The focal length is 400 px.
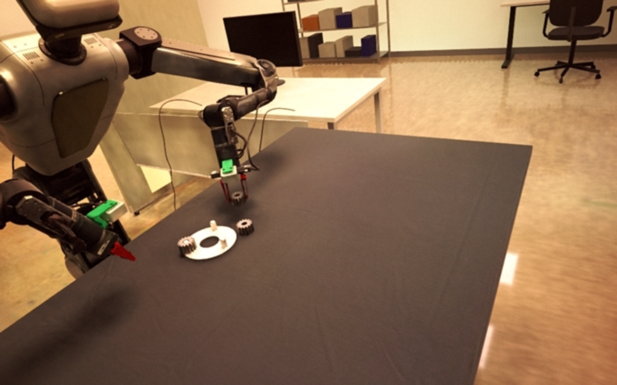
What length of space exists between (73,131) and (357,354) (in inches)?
34.95

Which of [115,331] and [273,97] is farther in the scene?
[273,97]

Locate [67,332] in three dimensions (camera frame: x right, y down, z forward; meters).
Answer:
(-0.491, 0.287, 0.825)

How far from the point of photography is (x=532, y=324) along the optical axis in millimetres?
1747

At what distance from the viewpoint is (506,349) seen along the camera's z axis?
1.66 metres

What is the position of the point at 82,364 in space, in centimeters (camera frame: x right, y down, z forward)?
(-41.8, 31.9, 74.7)

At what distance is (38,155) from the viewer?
100.6cm

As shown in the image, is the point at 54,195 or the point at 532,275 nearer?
the point at 54,195

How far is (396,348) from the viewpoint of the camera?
2.242 ft

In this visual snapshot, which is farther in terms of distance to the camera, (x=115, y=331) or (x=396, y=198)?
(x=396, y=198)

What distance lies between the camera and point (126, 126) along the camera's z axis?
2.69m

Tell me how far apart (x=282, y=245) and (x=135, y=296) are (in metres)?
0.35

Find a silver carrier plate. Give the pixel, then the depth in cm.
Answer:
(220, 232), 105.8 cm

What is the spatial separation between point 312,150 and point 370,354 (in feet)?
2.92

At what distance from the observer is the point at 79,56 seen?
3.021 feet

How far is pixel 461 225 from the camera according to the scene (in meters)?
0.95

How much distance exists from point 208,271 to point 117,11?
0.60 metres

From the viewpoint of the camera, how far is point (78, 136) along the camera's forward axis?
107.6 centimetres
